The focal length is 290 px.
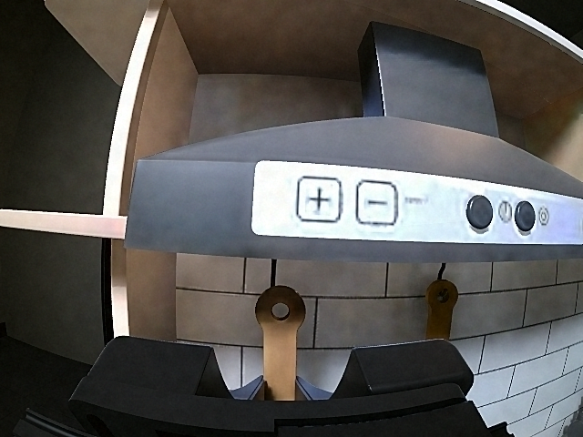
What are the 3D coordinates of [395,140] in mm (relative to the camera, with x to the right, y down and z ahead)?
(43, -32, 114)

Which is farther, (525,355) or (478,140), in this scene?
(525,355)

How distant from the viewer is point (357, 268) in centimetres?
19.7

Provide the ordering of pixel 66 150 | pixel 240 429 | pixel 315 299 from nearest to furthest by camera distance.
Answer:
pixel 240 429 → pixel 315 299 → pixel 66 150

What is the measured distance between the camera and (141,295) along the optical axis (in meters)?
0.135

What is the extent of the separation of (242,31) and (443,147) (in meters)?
0.138

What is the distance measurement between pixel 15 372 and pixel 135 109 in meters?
1.848

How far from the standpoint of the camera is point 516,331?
199 millimetres

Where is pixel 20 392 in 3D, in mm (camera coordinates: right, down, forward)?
(-1286, 828, 789)

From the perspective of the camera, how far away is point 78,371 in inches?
47.01

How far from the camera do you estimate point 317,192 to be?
0.091 meters

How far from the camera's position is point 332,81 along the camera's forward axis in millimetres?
215

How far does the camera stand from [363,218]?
0.300 ft

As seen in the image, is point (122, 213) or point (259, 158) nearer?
point (259, 158)

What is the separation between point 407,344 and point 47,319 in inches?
82.41

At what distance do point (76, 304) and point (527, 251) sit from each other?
1.902 meters

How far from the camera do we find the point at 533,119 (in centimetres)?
20.8
